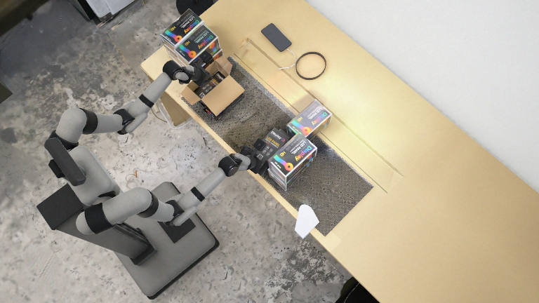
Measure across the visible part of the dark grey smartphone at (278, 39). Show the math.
Real span ≈ 16.0 cm
Endpoints: (265, 26), (287, 48)
Apparent span = √((287 − 265)² + (48 − 26)²) = 31 px
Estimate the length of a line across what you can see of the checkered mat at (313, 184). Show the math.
Real span ≈ 31.4 cm
Endpoints: (292, 206), (341, 156)
Apparent span = √((341 − 292)² + (206 − 156)²) = 70 px
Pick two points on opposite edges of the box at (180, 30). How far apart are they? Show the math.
Real span ≈ 20.6 cm
Endpoints: (165, 47), (196, 14)
Apparent span = √((196 − 165)² + (47 − 14)²) = 45 px
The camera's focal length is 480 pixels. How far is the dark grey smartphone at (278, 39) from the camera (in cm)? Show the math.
Distance = focal length × real span ÷ apparent span = 480 × 16.0 ÷ 31 = 247.7 cm
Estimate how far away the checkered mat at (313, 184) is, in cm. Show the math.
Distance = focal length × real span ÷ apparent span = 480 × 31.4 ÷ 70 = 215.3 cm
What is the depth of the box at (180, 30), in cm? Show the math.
Distance = focal length × real span ÷ apparent span = 480 × 20.6 ÷ 45 = 219.7 cm
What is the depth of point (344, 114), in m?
2.210
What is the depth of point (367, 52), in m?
2.310
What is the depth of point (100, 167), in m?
1.600
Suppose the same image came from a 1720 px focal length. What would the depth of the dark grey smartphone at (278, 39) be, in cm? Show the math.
Distance = focal length × real span ÷ apparent span = 1720 × 16.0 ÷ 31 = 887.7 cm
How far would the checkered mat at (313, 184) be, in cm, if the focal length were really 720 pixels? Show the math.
Distance = focal length × real span ÷ apparent span = 720 × 31.4 ÷ 70 = 323.0 cm
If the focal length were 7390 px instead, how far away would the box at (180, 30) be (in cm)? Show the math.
Distance = focal length × real span ÷ apparent span = 7390 × 20.6 ÷ 45 = 3383.0 cm
